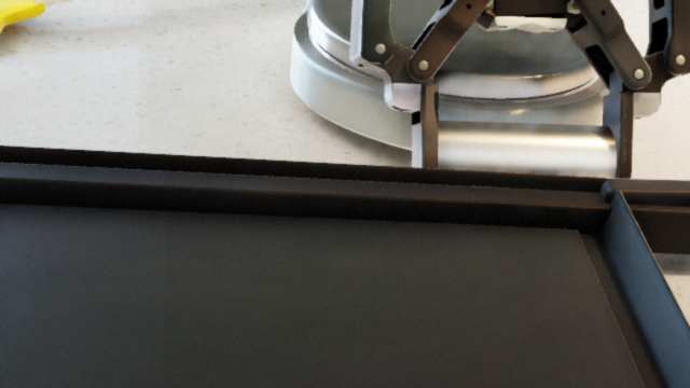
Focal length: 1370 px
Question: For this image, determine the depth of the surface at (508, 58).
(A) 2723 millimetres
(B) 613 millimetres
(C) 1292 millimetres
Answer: B

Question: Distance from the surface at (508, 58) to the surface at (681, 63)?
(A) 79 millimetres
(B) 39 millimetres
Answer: A

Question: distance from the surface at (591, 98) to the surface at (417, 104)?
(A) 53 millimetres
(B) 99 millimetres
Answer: B

